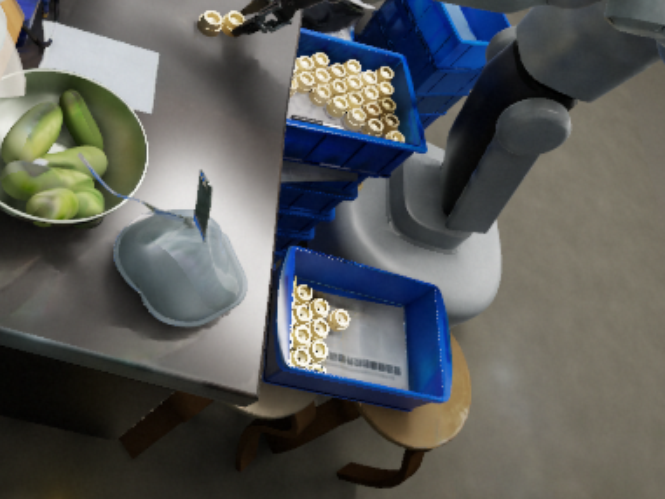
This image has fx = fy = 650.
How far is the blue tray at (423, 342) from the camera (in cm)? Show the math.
Physical size: about 25.1 cm
Edge pixels: (347, 399), (374, 267)
Size in the image = sqrt((374 - 347)^2 + (399 - 267)^2) = 135 px
Depth = focal length * physical size / size in the image = 650 * 25.1 / 135 = 120.9 cm
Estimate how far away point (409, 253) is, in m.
1.686
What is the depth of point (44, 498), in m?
1.291
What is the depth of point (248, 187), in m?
0.971
